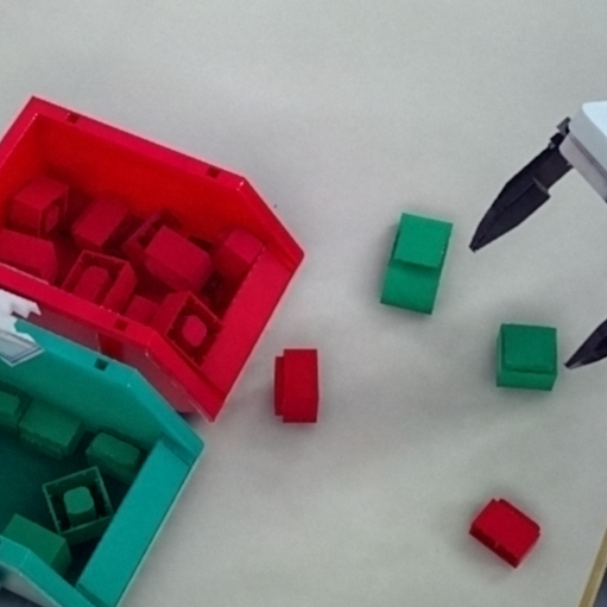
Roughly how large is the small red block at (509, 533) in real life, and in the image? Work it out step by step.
True size ≈ 3.2 cm
Endpoints: (481, 512), (530, 549)
Size in pixels = √((530 - 481)² + (549 - 512)²) = 61 px
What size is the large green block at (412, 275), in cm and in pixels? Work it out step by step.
True size ≈ 5.8 cm
Endpoints: (405, 308), (427, 217)
Size in pixels = √((427 - 405)² + (308 - 217)²) = 94 px
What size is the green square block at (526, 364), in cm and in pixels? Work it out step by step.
True size ≈ 3.7 cm
Endpoints: (526, 324), (526, 389)
Size in pixels = 389 - 324 = 65 px
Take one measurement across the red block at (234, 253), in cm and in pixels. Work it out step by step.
True size ≈ 2.3 cm
Endpoints: (216, 239), (248, 264)
Size in pixels = √((248 - 216)² + (264 - 239)²) = 41 px
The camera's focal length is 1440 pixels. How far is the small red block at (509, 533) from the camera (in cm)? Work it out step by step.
Depth = focal length · true size / size in pixels = 1440 · 3.2 / 61 = 75.5 cm
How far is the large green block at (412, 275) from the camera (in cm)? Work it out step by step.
Depth = focal length · true size / size in pixels = 1440 · 5.8 / 94 = 88.9 cm
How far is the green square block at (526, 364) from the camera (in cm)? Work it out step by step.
Depth = focal length · true size / size in pixels = 1440 · 3.7 / 65 = 82.0 cm
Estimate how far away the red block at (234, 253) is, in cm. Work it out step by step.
Depth = focal length · true size / size in pixels = 1440 · 2.3 / 41 = 80.8 cm
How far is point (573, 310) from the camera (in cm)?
83.5
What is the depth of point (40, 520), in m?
0.775
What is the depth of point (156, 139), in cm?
90.9
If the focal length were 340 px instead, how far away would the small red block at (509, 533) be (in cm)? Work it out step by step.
Depth = focal length · true size / size in pixels = 340 · 3.2 / 61 = 17.8 cm
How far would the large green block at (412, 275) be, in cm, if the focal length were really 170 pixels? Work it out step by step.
Depth = focal length · true size / size in pixels = 170 · 5.8 / 94 = 10.5 cm
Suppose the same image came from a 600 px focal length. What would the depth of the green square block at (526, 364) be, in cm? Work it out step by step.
Depth = focal length · true size / size in pixels = 600 · 3.7 / 65 = 34.2 cm
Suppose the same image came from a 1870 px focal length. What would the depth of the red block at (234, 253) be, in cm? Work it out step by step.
Depth = focal length · true size / size in pixels = 1870 · 2.3 / 41 = 104.9 cm
